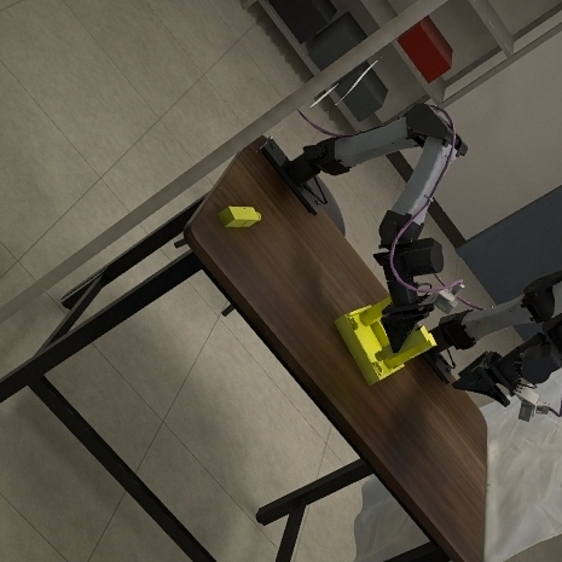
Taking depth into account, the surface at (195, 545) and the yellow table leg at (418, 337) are 0.74 m apart.
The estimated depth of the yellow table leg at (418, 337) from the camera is 2.05 m.
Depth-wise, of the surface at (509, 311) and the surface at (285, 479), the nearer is the surface at (509, 311).
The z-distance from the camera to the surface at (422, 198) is 2.04 m.
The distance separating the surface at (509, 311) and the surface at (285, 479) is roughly 1.11 m.
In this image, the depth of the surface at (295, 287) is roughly 2.06 m.
